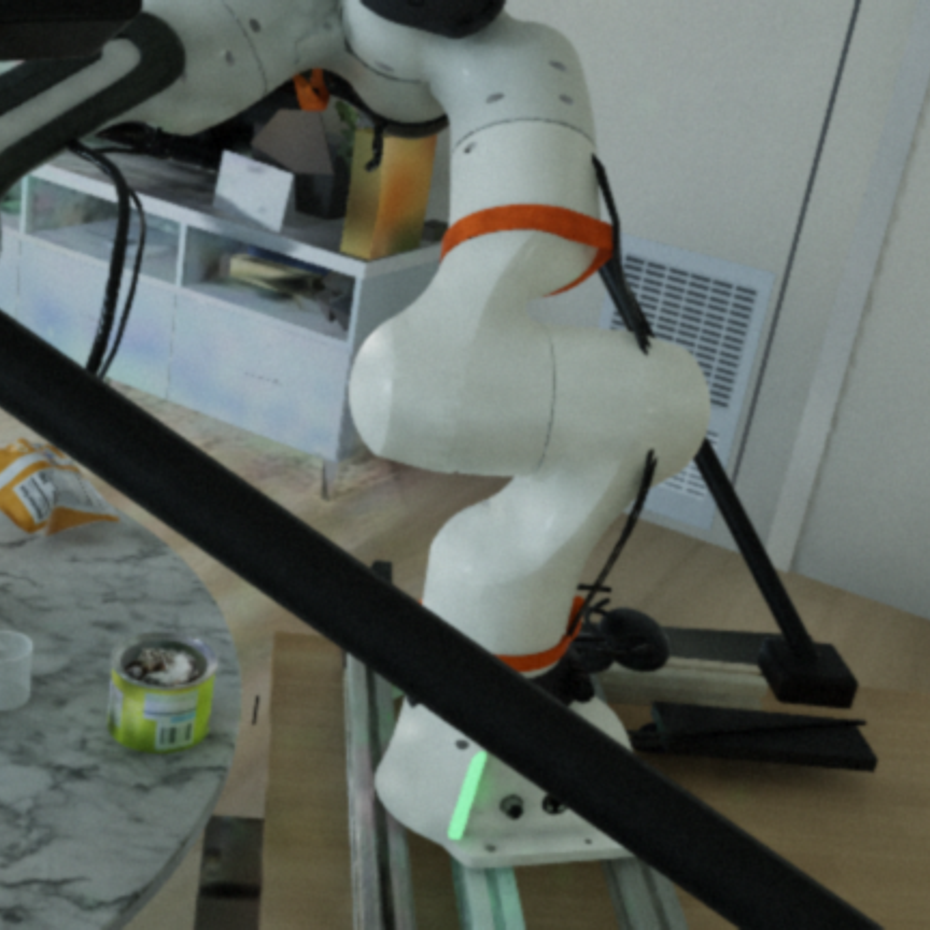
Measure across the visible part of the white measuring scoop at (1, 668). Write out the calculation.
Real size: about 6.6 cm
Opposite edges: (1, 631), (1, 709)
Size in pixels = 709 - 631 = 78 px
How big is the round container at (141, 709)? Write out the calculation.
Real size: about 10.2 cm
Opposite edges: (159, 752), (165, 633)
Size in pixels = sqrt((165 - 159)^2 + (752 - 633)^2) = 119 px
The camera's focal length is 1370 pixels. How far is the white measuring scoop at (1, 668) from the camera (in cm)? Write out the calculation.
Depth = focal length * real size / size in pixels = 1370 * 6.6 / 78 = 115.9 cm
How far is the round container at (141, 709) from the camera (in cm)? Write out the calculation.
Depth = focal length * real size / size in pixels = 1370 * 10.2 / 119 = 117.4 cm
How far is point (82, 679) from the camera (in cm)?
117.4
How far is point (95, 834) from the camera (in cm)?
99.4
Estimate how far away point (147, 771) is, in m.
1.071
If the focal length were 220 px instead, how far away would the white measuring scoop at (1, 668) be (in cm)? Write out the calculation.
Depth = focal length * real size / size in pixels = 220 * 6.6 / 78 = 18.6 cm
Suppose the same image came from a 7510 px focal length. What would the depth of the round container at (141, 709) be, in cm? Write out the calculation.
Depth = focal length * real size / size in pixels = 7510 * 10.2 / 119 = 643.7 cm
